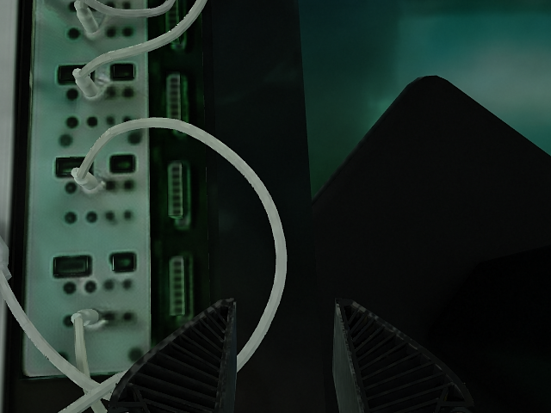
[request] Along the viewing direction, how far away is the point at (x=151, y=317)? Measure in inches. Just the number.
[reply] 10.2
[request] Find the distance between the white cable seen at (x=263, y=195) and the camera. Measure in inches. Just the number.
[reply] 7.5
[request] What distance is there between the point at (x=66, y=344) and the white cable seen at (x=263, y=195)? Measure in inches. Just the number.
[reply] 5.0
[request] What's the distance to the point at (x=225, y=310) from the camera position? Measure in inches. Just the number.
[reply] 5.6
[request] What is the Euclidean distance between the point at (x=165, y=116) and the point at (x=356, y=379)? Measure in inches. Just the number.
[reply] 8.0
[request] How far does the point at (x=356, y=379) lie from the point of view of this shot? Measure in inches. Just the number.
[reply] 4.5
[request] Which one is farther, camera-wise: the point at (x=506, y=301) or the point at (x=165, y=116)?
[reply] point at (x=506, y=301)
